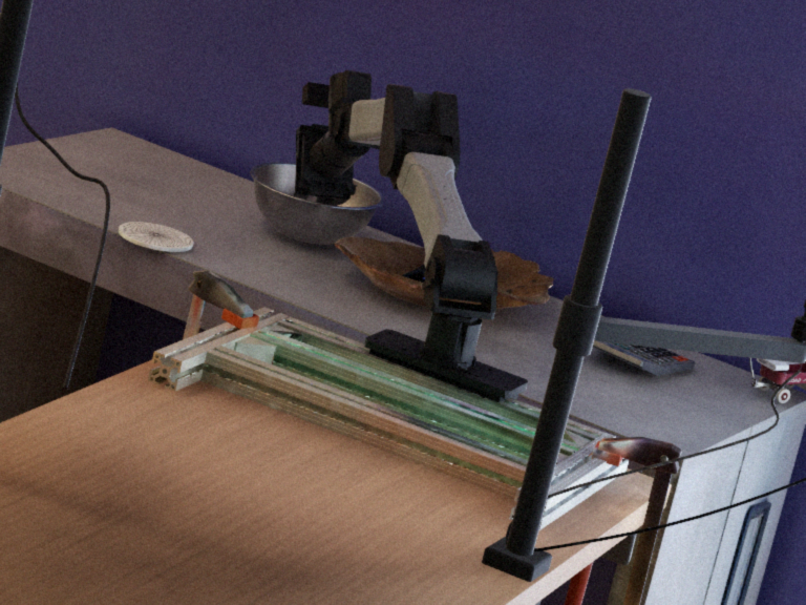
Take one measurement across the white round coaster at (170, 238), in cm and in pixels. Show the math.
True size ~ 10.5 cm
Edge pixels: (118, 227), (193, 246)
Apparent size = sqrt((193 - 118)**2 + (246 - 227)**2) = 77 px
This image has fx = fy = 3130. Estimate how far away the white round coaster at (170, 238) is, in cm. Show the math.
Distance from the camera = focal length * true size / apparent size = 3130 * 10.5 / 77 = 426.8 cm
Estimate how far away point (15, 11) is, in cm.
315.9
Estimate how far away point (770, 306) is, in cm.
436.9
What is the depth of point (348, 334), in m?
4.139
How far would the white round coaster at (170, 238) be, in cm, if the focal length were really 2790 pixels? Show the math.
Distance from the camera = focal length * true size / apparent size = 2790 * 10.5 / 77 = 380.5 cm
